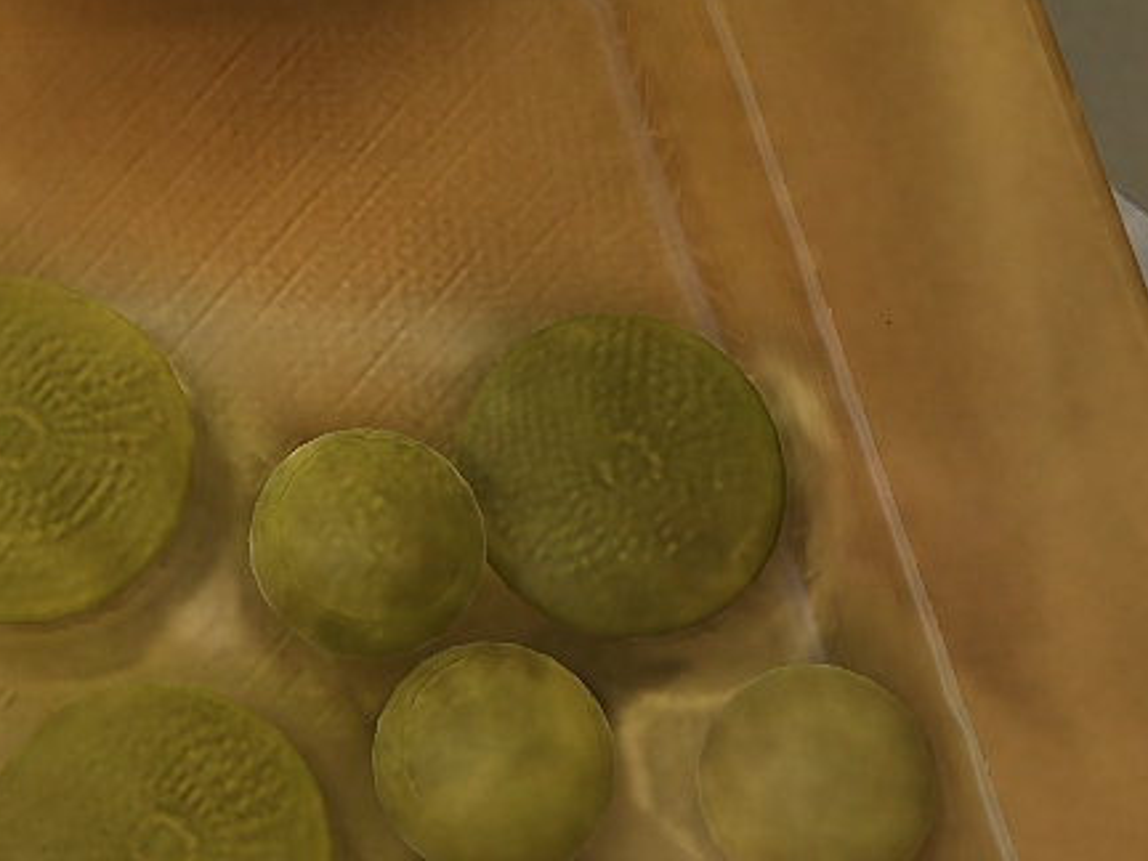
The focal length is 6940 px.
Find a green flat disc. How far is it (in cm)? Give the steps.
Pixel: (681, 522)
Opposite edges: (574, 316), (676, 631)
Size in pixels = √((676 - 574)² + (631 - 316)²) = 331 px
Real size ≈ 5.0 cm
Distance from the camera = focal length · real size / size in pixels = 6940 · 5.0 / 331 = 104.8 cm
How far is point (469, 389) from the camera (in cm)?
104.1
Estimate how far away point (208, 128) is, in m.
1.052
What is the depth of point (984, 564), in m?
1.015
